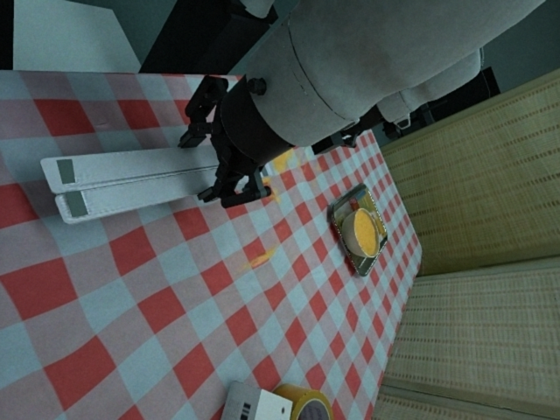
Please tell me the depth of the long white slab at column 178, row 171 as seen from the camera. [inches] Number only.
12
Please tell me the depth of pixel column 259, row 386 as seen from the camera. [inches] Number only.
15
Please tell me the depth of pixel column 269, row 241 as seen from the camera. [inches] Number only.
19
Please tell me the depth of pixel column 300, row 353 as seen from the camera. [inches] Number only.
18
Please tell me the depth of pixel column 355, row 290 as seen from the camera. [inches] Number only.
25
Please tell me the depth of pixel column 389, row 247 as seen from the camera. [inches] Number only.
33
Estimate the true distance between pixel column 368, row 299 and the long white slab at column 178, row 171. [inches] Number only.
22
